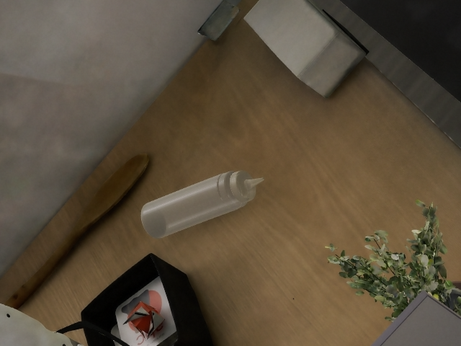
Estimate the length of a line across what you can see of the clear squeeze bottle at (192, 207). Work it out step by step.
Physical size ≈ 4.9 cm
Endpoints: (185, 188), (198, 223)
Apparent size = √((198 - 185)² + (223 - 188)²) = 37 px
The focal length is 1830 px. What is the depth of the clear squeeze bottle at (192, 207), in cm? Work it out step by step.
Depth = focal length × physical size / apparent size = 1830 × 4.9 / 37 = 242.4 cm
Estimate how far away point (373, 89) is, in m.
2.327
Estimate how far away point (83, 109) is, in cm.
260.3
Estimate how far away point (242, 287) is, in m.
2.319
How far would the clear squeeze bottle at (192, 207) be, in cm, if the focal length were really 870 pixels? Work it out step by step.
Depth = focal length × physical size / apparent size = 870 × 4.9 / 37 = 115.2 cm
